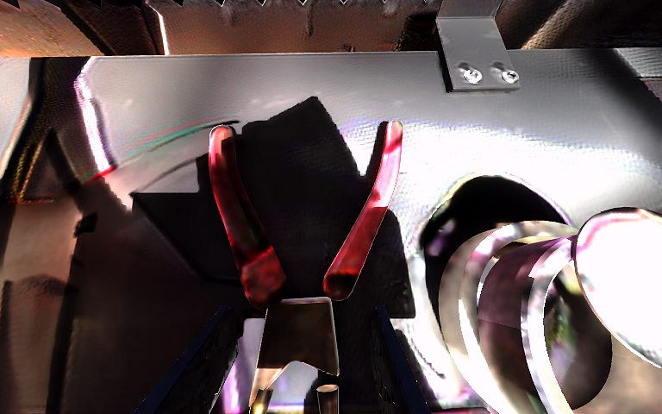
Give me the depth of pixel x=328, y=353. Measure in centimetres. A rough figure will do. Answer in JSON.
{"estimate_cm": 9}
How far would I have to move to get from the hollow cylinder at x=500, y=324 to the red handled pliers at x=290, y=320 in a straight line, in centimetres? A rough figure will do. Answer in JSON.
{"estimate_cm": 8}
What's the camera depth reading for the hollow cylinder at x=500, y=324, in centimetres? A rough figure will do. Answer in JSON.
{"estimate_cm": 8}
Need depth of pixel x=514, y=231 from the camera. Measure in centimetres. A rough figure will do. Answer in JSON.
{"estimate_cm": 10}
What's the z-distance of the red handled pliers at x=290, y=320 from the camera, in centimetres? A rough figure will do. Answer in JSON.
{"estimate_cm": 10}
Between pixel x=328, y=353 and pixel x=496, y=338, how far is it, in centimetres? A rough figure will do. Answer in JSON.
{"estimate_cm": 7}
